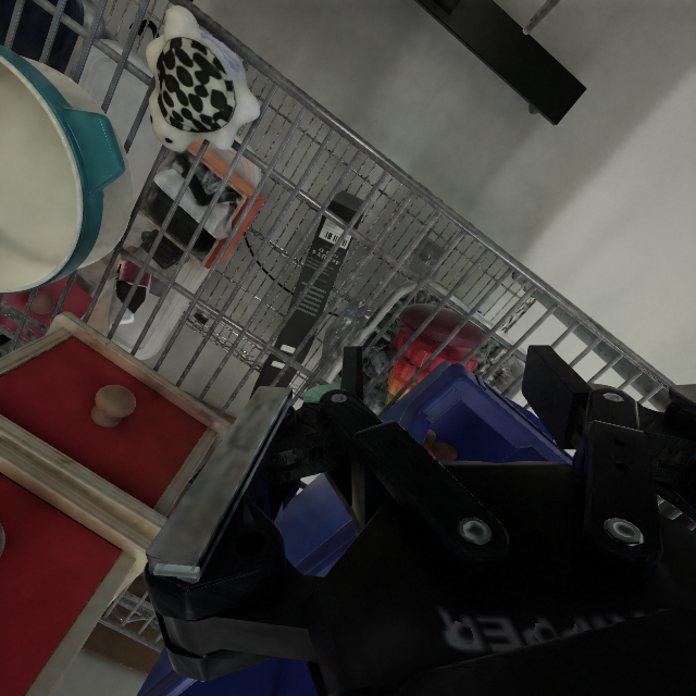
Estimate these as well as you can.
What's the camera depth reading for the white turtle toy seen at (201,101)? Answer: Approximately 22.5 cm
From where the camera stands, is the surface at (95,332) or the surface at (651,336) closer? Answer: The surface at (95,332)
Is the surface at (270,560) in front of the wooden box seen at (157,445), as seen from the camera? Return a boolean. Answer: True
